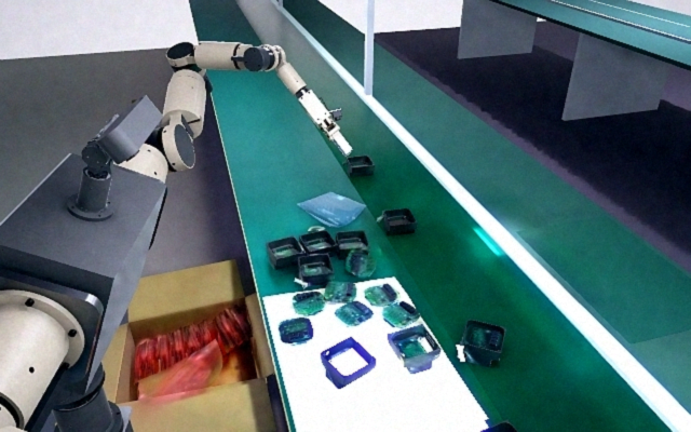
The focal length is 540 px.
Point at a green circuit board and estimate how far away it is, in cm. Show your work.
Position in the image: (290, 329)
Opposite edges: (279, 334), (313, 328)
Apparent size = √((313 - 279)² + (334 - 328)²) = 35 px
True size ≈ 8.1 cm
Depth = focal length · true size / apparent size = 540 · 8.1 / 35 = 125.0 cm
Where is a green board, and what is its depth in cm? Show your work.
Position in the image: (305, 304)
Opposite edges: (293, 306), (324, 301)
Apparent size = √((324 - 293)² + (306 - 301)²) = 31 px
True size ≈ 8.0 cm
Depth = focal length · true size / apparent size = 540 · 8.0 / 31 = 139.4 cm
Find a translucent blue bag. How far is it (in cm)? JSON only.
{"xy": [333, 216], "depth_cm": 171.1}
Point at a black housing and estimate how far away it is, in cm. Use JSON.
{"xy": [278, 260], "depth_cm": 150.2}
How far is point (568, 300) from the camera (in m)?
1.399
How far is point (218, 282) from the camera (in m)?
2.053
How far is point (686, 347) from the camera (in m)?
1.279
